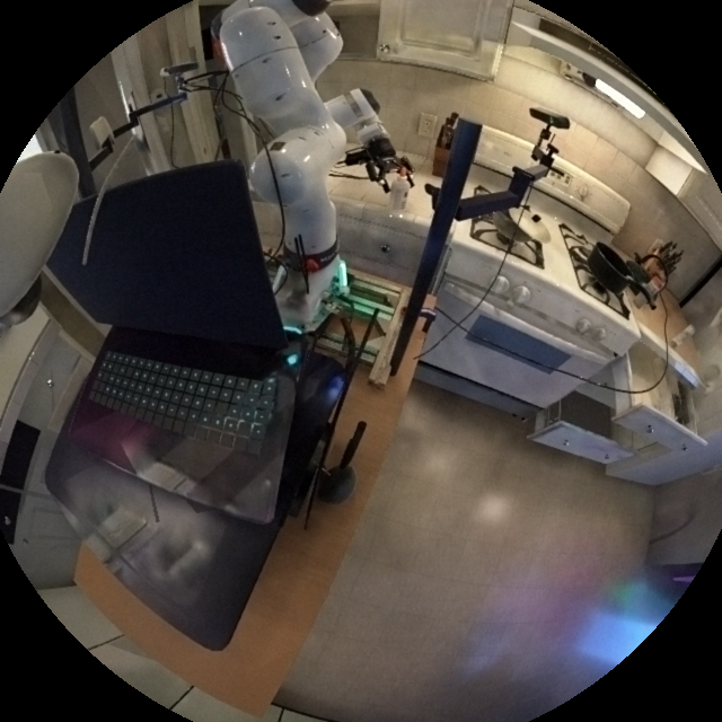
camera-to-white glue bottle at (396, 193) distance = 67.1 cm
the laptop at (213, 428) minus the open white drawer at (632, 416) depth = -28.8 cm
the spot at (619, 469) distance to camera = 103.2 cm
